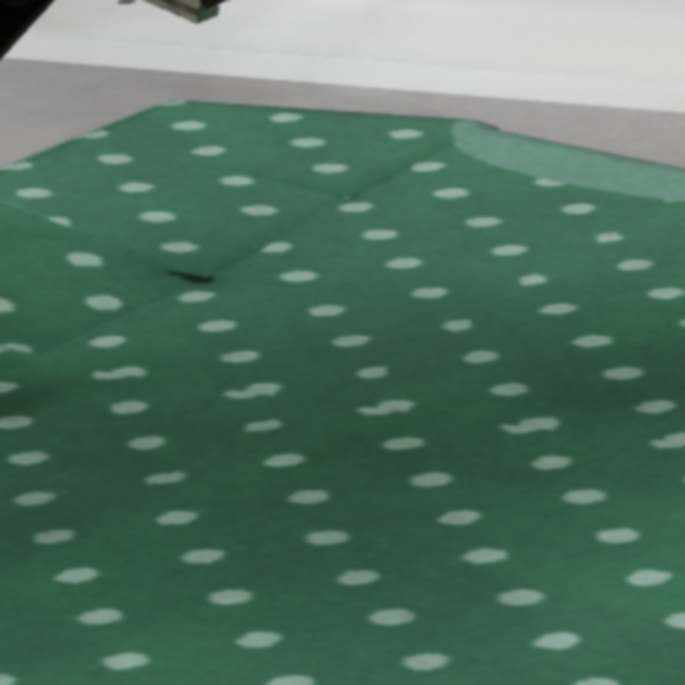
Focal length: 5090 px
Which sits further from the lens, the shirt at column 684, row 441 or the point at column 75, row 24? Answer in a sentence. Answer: Of the point at column 75, row 24 and the shirt at column 684, row 441, the more remote from the camera is the point at column 75, row 24.
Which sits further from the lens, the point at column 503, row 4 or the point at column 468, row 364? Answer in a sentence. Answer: Of the point at column 468, row 364 and the point at column 503, row 4, the more remote from the camera is the point at column 503, row 4.
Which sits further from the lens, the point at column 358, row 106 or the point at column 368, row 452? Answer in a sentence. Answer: Of the point at column 368, row 452 and the point at column 358, row 106, the more remote from the camera is the point at column 358, row 106.
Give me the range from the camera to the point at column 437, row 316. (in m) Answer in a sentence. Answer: The distance from the camera to the point at column 437, row 316 is 1.15 m.
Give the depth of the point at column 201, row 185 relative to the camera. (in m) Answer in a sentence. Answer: The point at column 201, row 185 lies at roughly 1.25 m from the camera.
